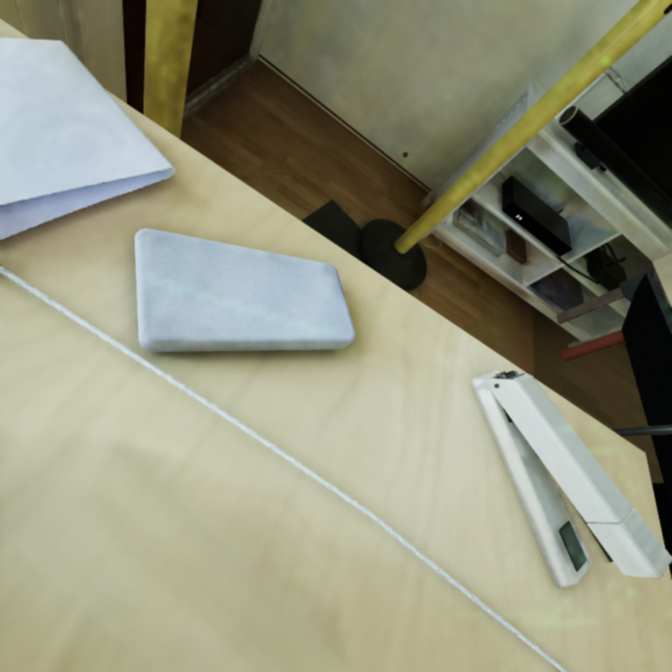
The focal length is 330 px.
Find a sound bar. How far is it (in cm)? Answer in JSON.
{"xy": [612, 158], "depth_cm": 110.7}
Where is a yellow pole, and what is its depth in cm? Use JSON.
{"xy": [404, 255], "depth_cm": 138.4}
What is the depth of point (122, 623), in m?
0.115
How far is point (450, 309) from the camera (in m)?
1.486
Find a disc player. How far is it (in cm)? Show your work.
Pixel: (535, 215)
Edges: (502, 189), (572, 246)
Span in pixels = √((572 − 502)² + (246 − 189)²) = 90 px
Actual span ≈ 39.0 cm
Distance = focal length × actual span ÷ span in pixels = 330 × 39.0 ÷ 90 = 143.0 cm
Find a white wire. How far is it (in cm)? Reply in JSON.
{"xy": [34, 291], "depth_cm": 13.7}
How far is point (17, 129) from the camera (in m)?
0.140
